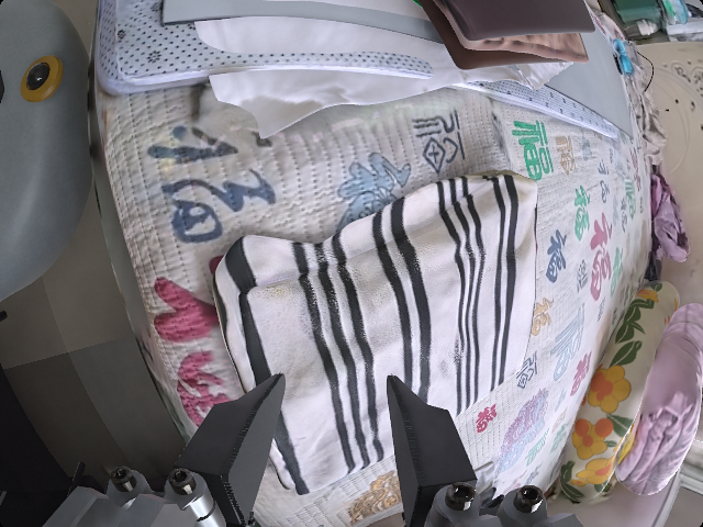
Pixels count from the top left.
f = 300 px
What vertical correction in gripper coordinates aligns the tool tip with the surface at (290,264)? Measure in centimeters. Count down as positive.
-3.0

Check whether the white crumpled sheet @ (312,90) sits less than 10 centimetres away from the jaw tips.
no

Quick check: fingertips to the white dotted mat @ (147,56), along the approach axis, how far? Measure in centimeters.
5.4

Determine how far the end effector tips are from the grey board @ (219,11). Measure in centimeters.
23.9

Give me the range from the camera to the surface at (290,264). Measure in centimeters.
19.7

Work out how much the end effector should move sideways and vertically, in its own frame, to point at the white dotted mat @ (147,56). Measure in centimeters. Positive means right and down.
-12.9, -17.6

